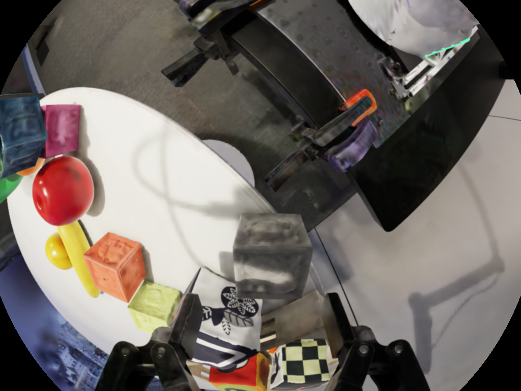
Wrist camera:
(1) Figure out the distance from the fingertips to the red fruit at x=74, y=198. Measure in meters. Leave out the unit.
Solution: 0.192
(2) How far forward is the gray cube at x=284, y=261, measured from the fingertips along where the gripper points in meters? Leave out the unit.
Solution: 0.020
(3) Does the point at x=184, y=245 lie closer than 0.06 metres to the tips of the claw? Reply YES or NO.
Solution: NO
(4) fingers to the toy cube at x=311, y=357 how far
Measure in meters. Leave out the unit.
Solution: 0.209
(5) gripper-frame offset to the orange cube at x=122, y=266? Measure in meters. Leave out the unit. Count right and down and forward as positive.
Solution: (-0.139, 0.018, 0.030)
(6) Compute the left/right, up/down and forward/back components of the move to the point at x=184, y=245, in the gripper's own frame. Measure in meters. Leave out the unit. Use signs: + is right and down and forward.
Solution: (-0.080, 0.014, 0.072)
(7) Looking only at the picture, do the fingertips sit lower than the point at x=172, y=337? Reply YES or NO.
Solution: NO
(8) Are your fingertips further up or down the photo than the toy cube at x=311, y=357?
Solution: up
